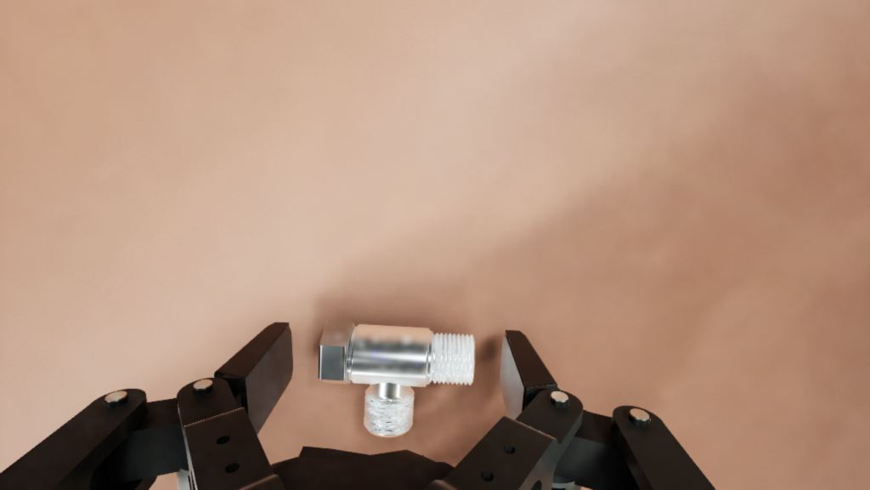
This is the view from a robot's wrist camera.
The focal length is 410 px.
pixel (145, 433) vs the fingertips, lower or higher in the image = lower
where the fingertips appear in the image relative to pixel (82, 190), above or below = below
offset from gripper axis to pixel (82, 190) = left: 12.6 cm; up: 5.9 cm
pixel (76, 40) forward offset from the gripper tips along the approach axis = 2.0 cm
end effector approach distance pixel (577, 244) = 1.0 cm
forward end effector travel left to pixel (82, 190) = 1.2 cm
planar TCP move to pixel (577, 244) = right: 7.2 cm; up: 3.7 cm
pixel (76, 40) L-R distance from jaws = left: 12.4 cm
